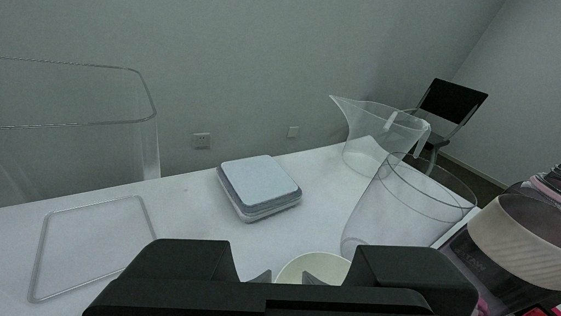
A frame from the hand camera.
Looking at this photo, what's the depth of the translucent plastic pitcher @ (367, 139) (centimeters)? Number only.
43.1
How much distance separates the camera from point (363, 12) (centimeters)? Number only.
123.7
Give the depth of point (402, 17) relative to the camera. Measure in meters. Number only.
1.454
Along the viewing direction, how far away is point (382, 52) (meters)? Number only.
1.552
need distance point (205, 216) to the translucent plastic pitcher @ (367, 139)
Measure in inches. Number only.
13.8
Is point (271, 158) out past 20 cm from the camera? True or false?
True.
